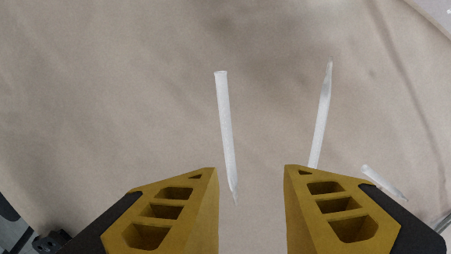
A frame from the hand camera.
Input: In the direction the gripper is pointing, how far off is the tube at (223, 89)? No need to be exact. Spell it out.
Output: five centimetres
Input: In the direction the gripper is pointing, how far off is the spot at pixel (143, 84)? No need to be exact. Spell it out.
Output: five centimetres
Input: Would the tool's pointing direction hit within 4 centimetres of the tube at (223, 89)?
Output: yes
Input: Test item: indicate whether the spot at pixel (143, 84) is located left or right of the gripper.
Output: left
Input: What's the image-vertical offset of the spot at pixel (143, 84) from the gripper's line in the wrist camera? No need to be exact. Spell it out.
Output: up two centimetres
